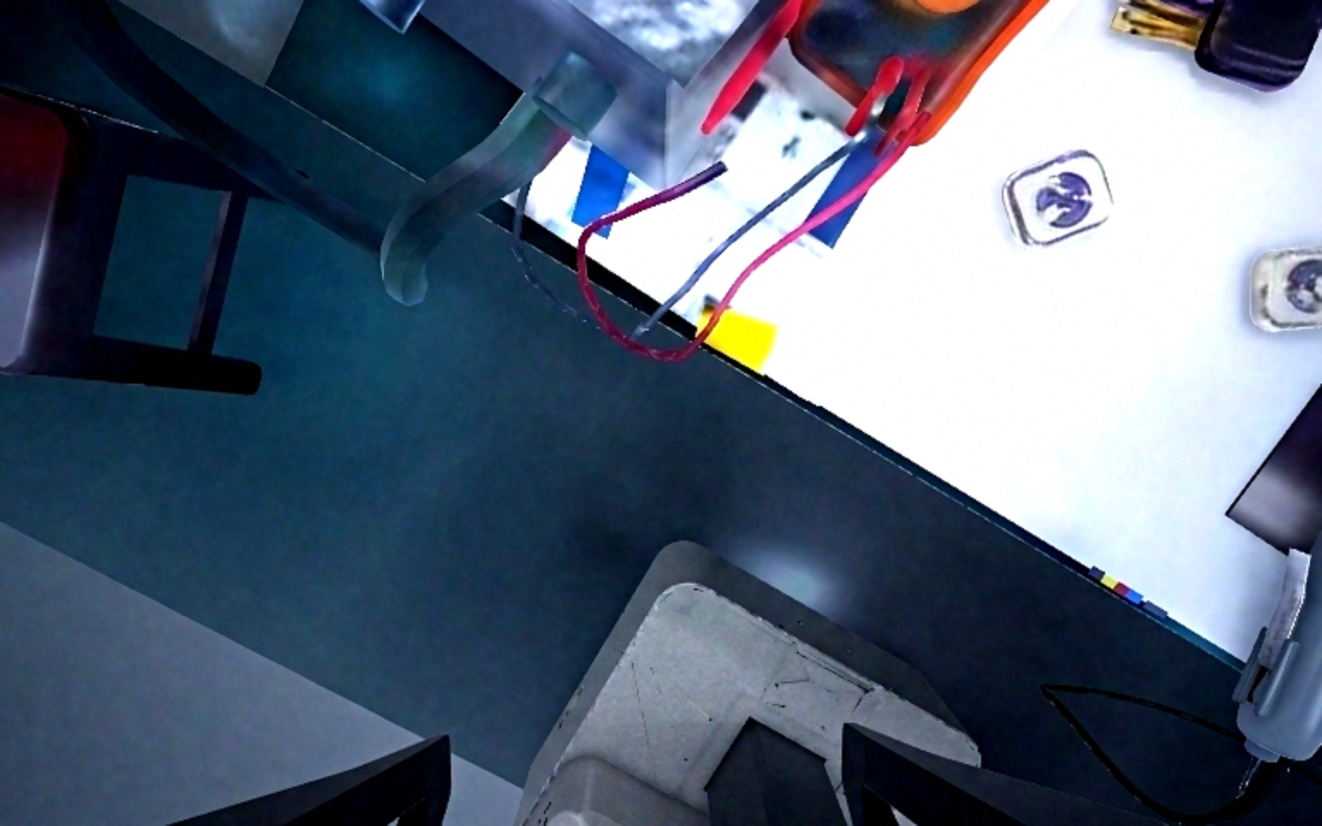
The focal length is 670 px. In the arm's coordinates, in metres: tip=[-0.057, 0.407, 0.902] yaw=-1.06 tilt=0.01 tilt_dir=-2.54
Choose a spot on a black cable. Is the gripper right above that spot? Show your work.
Black cable: at (1254, 794)
Going straight down, the gripper lands at: (658, 399)
Error right in the image ≈ 0.310 m
Error up in the image ≈ -0.140 m
Image right, in the arm's axes = (cos(yaw), sin(yaw)) = (cos(-1.06), sin(-1.06)) = (0.489, -0.872)
Image up, in the arm's axes = (-sin(yaw), cos(yaw)) = (0.872, 0.489)
Move = error right × image right + error up × image up = 0.310 × (0.489, -0.872) + (-0.140) × (0.872, 0.489) = (0.030, -0.339) m
New position = tip + move = (-0.057, 0.407) + (0.030, -0.339) = (-0.027, 0.068) m
Length of the move = √(0.030² + (-0.339)²) = 0.340 m
Lined up (within 0.02 m)? 0.340 ≥ 0.02, so no
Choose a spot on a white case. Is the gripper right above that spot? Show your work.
White case: at (1066, 198)
Going straight down, the gripper lands at: (658, 399)
Error right in the image ≈ 0.194 m
Error up in the image ≈ 0.161 m
Image right, in the arm's axes = (cos(yaw), sin(yaw)) = (cos(-1.06), sin(-1.06)) = (0.489, -0.872)
Image up, in the arm's axes = (-sin(yaw), cos(yaw)) = (0.872, 0.489)
Move = error right × image right + error up × image up = 0.194 × (0.489, -0.872) + 0.161 × (0.872, 0.489) = (0.235, -0.090) m
New position = tip + move = (-0.057, 0.407) + (0.235, -0.090) = (0.178, 0.317) m
Length of the move = √(0.235² + (-0.090)²) = 0.252 m
Lined up (within 0.02 m)? 0.252 ≥ 0.02, so no
